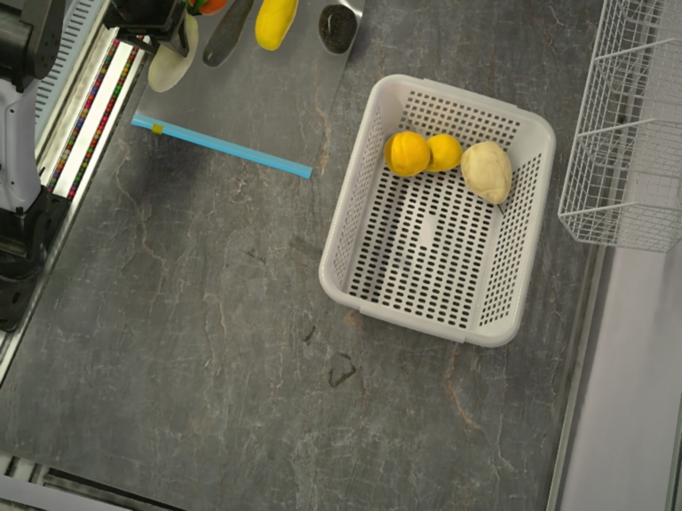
### the depth at the white wire basket at pixel <631, 205>? [metres]
1.01

### How far would I have to move to get from the yellow long squash at pixel <275, 11> to the white plastic basket at pixel <530, 134> in a straight line? [metres]
0.41

### is the cream-colored vegetable at pixel <486, 175> closer than 0.6 m to the camera
Return a boolean.
False

